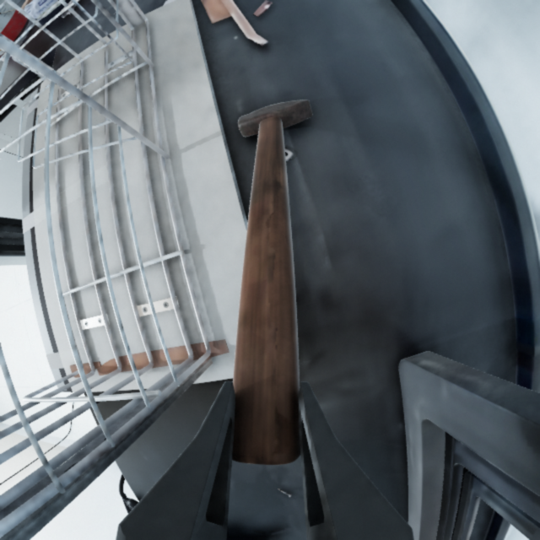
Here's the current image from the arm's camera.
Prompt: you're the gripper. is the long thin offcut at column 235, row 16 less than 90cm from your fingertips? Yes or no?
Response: Yes

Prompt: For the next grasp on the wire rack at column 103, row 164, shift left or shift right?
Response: Left

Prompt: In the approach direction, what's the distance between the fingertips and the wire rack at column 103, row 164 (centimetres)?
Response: Approx. 24.4cm

